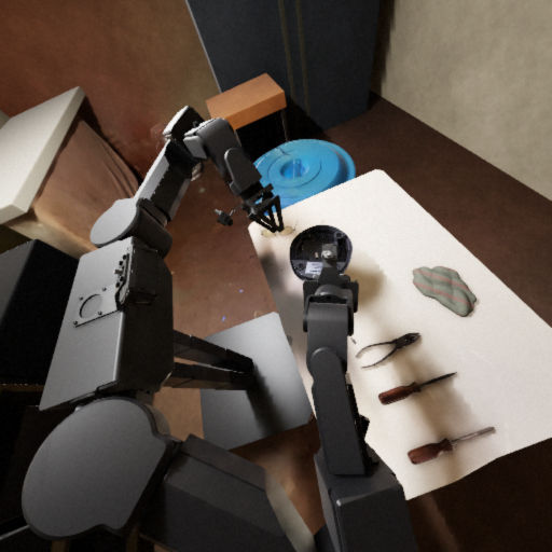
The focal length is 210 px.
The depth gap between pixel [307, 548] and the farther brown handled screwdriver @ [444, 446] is 17.4 cm.
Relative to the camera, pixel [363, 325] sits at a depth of 60.6 cm.
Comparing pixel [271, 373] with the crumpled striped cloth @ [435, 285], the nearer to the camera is the crumpled striped cloth @ [435, 285].
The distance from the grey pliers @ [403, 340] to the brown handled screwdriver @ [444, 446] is 22.1 cm.
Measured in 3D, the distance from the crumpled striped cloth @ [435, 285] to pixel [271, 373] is 90.0 cm.
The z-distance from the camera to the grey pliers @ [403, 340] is 55.4 cm.
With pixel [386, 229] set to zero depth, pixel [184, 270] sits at 127.2 cm.
